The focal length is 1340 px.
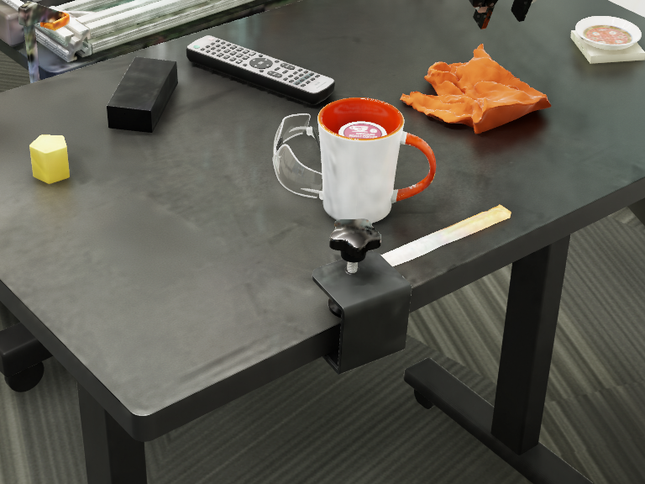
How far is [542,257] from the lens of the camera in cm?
198.2

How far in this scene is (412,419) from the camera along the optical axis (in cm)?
238.2

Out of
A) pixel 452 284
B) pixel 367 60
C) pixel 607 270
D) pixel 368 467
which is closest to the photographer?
pixel 452 284

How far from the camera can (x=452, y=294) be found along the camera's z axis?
2.68m

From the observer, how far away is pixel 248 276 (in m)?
1.35

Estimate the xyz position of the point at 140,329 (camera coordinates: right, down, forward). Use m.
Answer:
(-0.172, 0.083, 1.272)

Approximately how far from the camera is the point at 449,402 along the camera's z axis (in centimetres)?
231.1

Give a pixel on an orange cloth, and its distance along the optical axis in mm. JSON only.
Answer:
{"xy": [488, 91], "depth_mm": 1631}

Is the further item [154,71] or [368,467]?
[368,467]

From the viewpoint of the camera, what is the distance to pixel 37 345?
237.1cm

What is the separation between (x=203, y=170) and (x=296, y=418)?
37.97 inches

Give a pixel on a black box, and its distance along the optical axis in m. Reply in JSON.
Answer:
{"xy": [147, 97], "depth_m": 1.580}

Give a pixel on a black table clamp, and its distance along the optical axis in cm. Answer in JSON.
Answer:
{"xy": [372, 303], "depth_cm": 124.9}

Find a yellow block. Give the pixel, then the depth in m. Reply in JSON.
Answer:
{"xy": [48, 161], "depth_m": 1.461}

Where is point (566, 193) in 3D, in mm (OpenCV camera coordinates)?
(272, -54, 1485)

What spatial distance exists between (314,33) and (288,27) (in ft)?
0.13

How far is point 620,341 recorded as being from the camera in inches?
100.95

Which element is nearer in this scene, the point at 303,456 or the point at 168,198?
the point at 168,198

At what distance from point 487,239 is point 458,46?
17.71 inches

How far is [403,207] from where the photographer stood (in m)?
1.46

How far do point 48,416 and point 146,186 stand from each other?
3.358 feet
